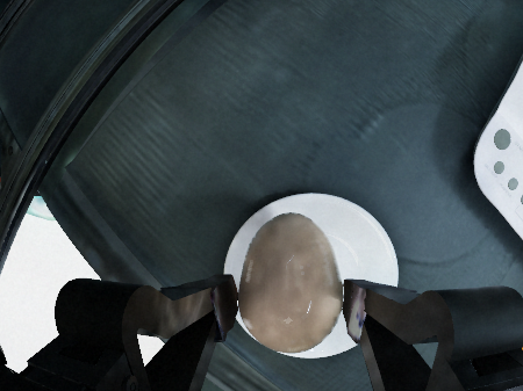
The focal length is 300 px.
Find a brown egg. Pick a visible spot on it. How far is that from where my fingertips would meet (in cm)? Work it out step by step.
Where the fingertips would meet: at (291, 288), depth ≈ 13.0 cm
Brown egg: at (283, 277), depth ≈ 10.2 cm
Forward = object depth − fingertip depth = 10.2 − 13.0 = -2.8 cm
Right of the fingertips ≈ -0.2 cm
Down from the fingertips ≈ -1.4 cm
Straight-line distance = √(forward² + right² + down²) = √((-2.8)² + (-0.2)² + (-1.4)²) = 3.1 cm
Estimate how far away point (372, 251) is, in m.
0.165
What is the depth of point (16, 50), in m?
0.177
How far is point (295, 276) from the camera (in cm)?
10.2
